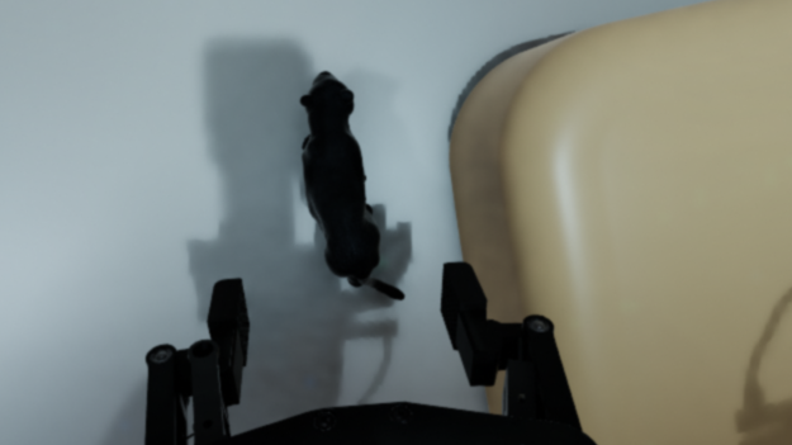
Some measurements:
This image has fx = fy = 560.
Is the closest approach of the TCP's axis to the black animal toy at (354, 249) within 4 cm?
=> Yes
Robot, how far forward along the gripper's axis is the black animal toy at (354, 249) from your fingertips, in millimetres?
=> 55 mm from the fingertips.
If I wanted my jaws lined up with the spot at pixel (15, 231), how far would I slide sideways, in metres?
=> Should be 0.150 m to the left.
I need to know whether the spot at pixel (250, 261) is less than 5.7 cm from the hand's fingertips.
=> No
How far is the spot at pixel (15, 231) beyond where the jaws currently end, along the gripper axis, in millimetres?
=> Roughly 107 mm ahead of the tips.
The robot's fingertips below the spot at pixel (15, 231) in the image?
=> Yes.
